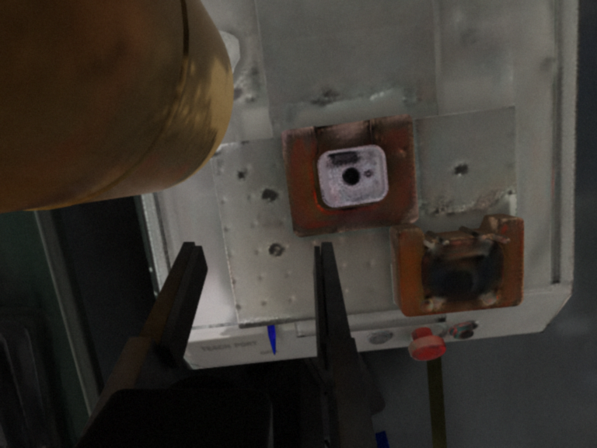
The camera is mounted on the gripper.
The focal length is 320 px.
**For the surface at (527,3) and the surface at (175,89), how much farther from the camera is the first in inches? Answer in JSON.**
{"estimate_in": 7}

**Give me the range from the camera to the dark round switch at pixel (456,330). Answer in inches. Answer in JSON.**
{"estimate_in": 12}

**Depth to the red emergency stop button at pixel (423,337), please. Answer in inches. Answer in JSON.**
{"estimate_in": 11}

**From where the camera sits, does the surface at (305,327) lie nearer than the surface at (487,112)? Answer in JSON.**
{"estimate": false}

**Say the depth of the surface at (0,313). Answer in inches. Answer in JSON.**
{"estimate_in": 12}

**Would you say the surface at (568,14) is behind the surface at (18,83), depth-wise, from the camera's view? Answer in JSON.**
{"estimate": true}

